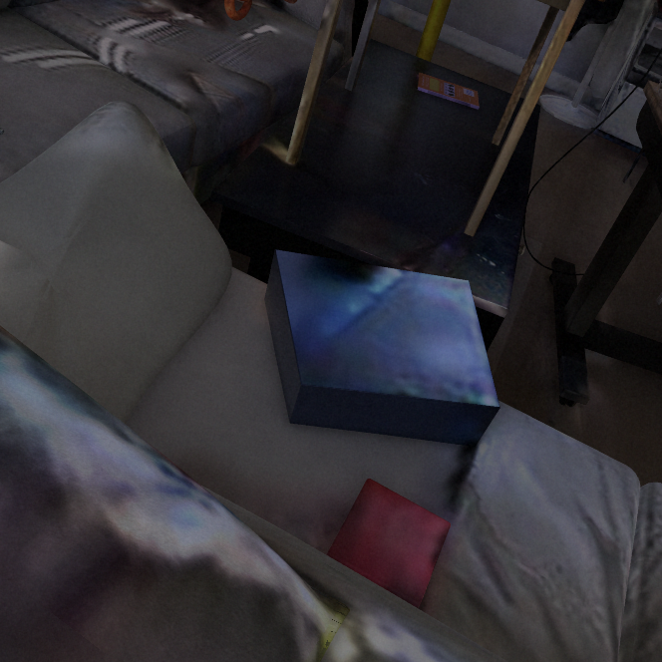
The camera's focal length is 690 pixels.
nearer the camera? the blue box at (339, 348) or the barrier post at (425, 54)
The blue box
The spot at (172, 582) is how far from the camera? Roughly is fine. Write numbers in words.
Forty-three centimetres
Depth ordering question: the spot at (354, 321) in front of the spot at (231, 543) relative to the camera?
No
